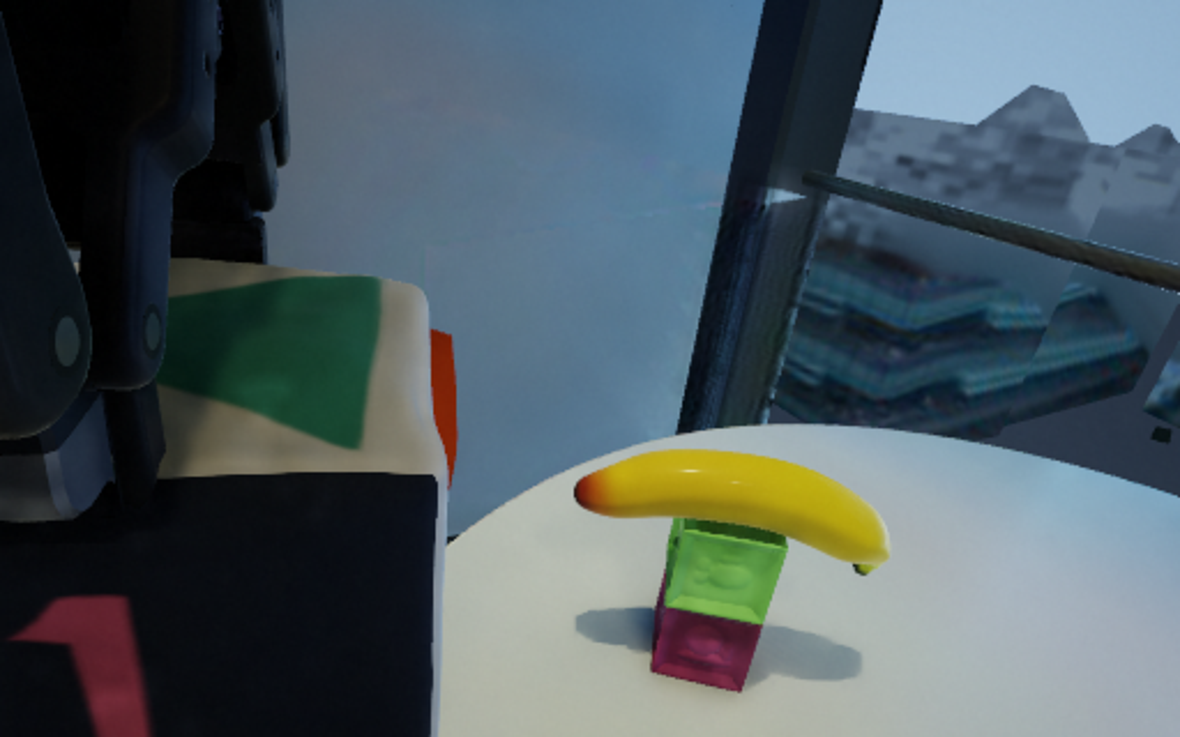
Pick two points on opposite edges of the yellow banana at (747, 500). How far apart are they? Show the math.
True span ≈ 14.9 cm
Endpoints: (603, 467), (886, 532)
Span in pixels = √((886 − 603)² + (532 − 467)²) = 290 px
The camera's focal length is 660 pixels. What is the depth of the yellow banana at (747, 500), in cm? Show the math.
Depth = focal length × true span / span in pixels = 660 × 14.9 / 290 = 33.9 cm
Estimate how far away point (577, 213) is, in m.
1.36
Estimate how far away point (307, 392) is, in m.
0.10
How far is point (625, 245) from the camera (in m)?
1.44
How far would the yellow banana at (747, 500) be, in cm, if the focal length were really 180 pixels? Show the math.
Depth = focal length × true span / span in pixels = 180 × 14.9 / 290 = 9.2 cm
